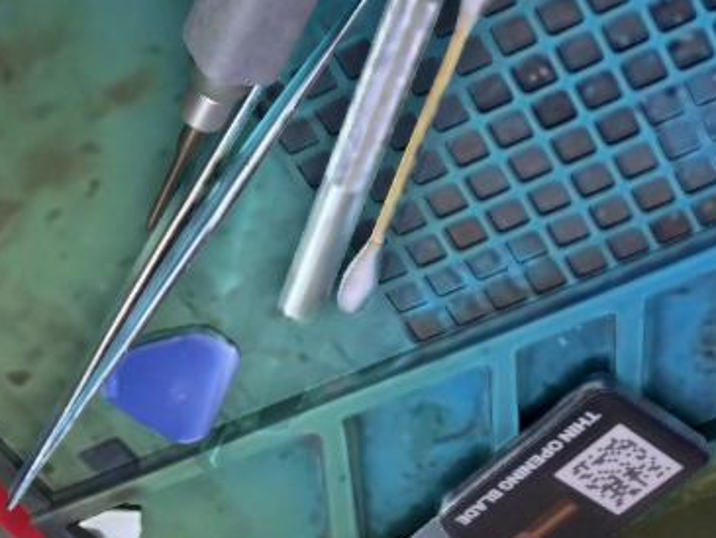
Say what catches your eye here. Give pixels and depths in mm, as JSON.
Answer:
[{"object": "grey precision screwdriver", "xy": [234, 30], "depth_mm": 244}, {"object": "metal pry blade", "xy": [591, 442], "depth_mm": 310}, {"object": "blue pry pick", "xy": [169, 387], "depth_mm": 309}, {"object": "steel tweezers", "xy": [124, 319], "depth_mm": 287}]

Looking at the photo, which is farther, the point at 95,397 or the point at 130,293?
the point at 95,397

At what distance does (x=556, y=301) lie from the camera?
29.7 centimetres

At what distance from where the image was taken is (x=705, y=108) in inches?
10.81

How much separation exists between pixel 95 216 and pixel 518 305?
77 millimetres

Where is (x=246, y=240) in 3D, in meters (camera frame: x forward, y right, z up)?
(0.289, -0.019, 0.005)

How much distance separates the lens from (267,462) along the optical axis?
1.067 feet

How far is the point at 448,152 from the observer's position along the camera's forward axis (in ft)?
0.913

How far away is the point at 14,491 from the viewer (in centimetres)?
31.7

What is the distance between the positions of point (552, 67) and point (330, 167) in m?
0.039

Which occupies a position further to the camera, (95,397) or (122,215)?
(95,397)

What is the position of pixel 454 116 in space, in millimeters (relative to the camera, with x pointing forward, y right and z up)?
(275, 16, 25)

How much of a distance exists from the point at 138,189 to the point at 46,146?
1.7 cm

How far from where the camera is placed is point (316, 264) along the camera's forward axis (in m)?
0.283

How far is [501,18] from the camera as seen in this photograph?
0.262 m

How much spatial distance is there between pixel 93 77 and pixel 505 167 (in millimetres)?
69

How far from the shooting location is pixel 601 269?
0.296m
